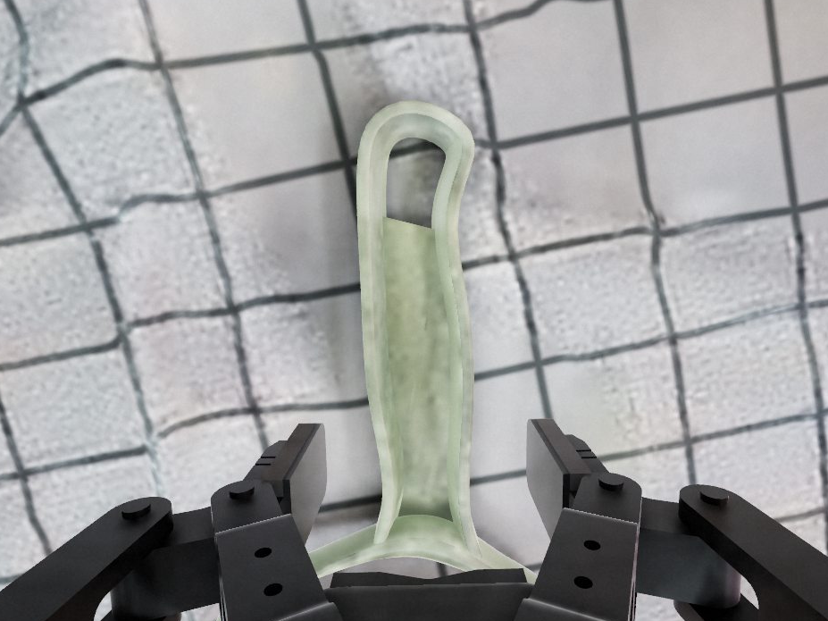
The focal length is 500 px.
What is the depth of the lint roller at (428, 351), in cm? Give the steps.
Real span ≈ 14.0 cm
Endpoints: (423, 558), (434, 104)
Span in pixels = √((434 − 423)² + (558 − 104)²) = 454 px
Depth = focal length × real span ÷ span in pixels = 500 × 14.0 ÷ 454 = 15.4 cm
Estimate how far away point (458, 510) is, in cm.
16.1
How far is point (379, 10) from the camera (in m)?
0.155
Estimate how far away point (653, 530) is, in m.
0.097
